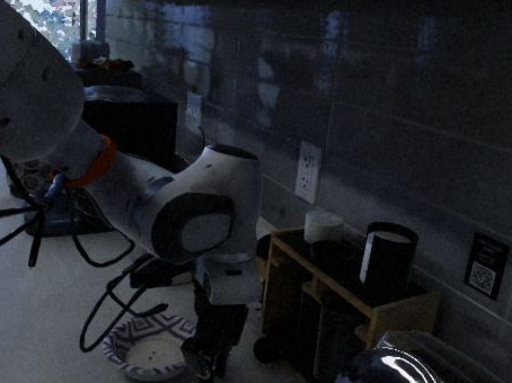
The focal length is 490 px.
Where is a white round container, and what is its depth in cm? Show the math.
Position in the image: (323, 220)
Edges: (304, 227), (342, 227)
Apparent size = 342 - 304 = 38 px
Actual size: about 6.1 cm
Depth = focal length * actual size / apparent size = 490 * 6.1 / 38 = 78.7 cm
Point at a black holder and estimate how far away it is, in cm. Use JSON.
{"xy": [382, 243], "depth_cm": 62.3}
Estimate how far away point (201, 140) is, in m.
1.416
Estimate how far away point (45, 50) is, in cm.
39.9
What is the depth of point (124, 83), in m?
1.744
